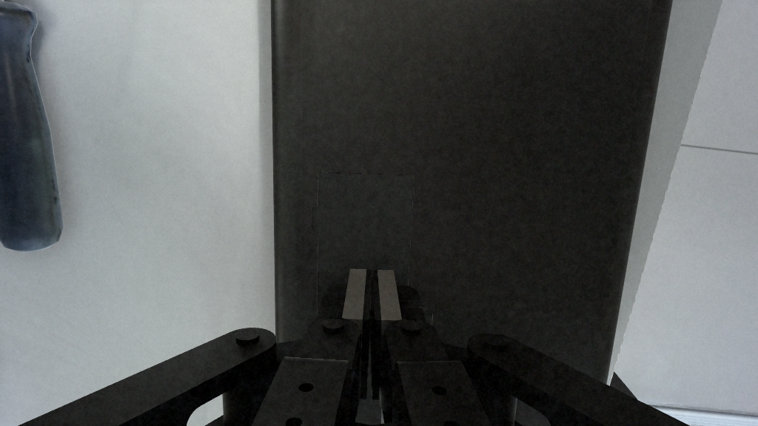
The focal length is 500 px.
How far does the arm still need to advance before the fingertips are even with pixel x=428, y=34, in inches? 1.0 in
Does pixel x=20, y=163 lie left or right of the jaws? left
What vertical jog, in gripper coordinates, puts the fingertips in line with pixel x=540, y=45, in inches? up by 3.1 in
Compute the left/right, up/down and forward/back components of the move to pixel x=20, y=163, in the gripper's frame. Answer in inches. left by 4.9 in, up by 1.5 in, forward by 1.5 in
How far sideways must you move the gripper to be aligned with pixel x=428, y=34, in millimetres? right by 18 mm
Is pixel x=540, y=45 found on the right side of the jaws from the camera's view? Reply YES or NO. YES
